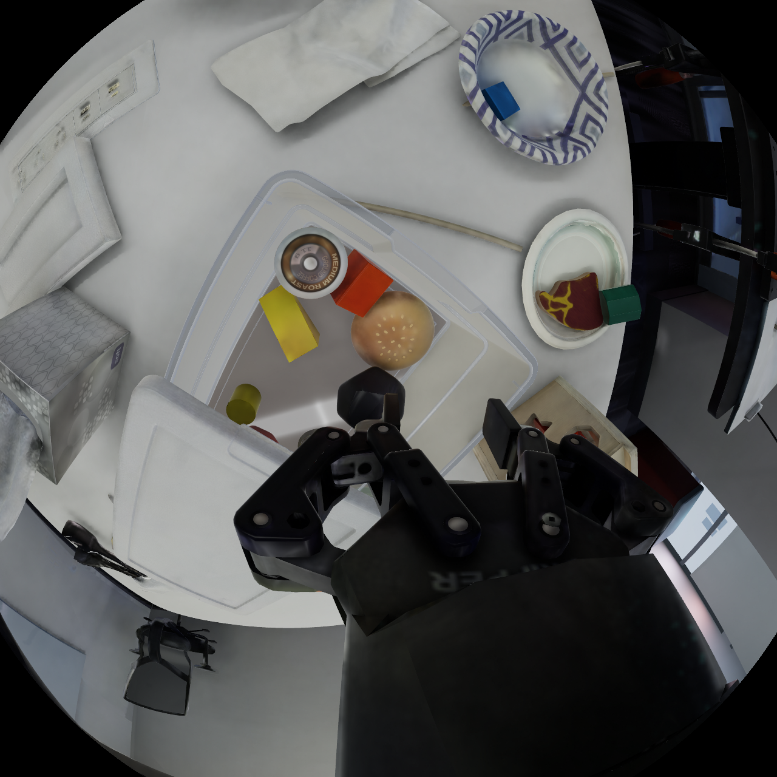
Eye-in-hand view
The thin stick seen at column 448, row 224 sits 16.5 cm from the gripper's fingertips.
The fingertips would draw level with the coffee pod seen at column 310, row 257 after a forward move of 6.4 cm.
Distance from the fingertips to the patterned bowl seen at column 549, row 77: 32.0 cm.
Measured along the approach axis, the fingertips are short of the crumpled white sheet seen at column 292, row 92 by 7.1 cm.
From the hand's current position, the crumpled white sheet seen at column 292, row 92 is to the left.
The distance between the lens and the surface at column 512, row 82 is 16.7 cm.
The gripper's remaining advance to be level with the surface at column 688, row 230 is 7.8 cm.
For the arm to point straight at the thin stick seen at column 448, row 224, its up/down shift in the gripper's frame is 11.1 cm up.
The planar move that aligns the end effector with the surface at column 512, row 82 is 7.8 cm right and 25.7 cm up.
